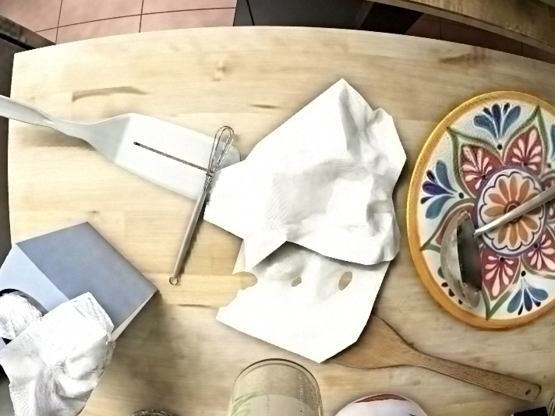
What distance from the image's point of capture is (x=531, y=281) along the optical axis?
38.9 cm

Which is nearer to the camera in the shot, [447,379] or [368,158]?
[368,158]

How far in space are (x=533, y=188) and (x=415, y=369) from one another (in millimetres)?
251

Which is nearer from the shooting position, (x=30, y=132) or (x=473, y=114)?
(x=473, y=114)

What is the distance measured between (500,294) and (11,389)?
1.641ft

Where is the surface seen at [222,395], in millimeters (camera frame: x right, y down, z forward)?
(-64, 215, 415)

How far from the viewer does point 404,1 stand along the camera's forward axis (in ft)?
1.43

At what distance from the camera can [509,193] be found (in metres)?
0.39

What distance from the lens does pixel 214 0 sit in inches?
49.74

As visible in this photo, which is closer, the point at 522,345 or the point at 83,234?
the point at 83,234

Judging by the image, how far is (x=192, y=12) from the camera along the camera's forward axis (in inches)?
49.91

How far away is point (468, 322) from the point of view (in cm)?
38.6

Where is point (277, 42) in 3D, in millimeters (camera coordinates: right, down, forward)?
(0, -171, 381)

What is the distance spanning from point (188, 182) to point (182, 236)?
0.185ft

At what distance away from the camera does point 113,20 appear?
1.27 meters

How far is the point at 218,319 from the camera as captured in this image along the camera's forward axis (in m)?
0.40

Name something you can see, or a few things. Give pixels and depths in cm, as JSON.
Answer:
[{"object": "blue tissue box", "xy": [73, 292], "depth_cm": 28.2}, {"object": "white crumpled sheet", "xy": [326, 219], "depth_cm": 38.3}]

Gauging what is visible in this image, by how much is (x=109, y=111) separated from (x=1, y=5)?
5.113 feet
